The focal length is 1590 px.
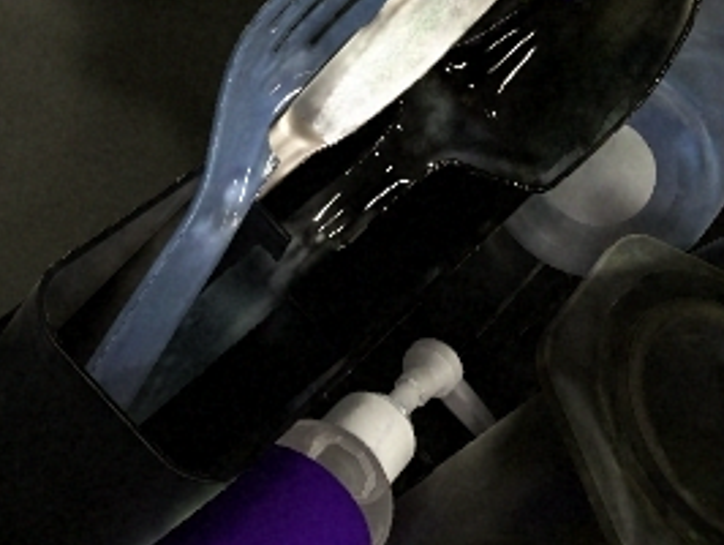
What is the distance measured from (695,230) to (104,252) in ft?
0.67

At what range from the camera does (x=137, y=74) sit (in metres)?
0.54

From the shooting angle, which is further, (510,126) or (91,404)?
(510,126)

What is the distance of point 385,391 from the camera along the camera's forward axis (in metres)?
0.54

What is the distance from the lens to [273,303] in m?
0.37

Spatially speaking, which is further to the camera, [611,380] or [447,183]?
[447,183]

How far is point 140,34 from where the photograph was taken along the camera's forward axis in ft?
1.81

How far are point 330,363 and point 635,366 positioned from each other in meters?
0.07

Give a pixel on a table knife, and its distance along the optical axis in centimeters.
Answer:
(439, 14), 35.1 centimeters

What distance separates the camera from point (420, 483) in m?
0.46

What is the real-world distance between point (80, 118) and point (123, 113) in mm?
18

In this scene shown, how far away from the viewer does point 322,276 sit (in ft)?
1.55

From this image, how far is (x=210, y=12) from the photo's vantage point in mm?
577

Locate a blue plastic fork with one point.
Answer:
[191,243]

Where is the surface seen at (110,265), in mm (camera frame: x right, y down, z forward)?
(-56, -2, 353)

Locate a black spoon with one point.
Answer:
[619, 6]

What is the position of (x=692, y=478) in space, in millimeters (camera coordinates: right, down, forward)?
(89, 56, 436)

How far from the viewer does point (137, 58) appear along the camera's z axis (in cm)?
54.7

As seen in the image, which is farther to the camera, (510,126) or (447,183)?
(447,183)

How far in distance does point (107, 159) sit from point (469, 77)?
0.608ft
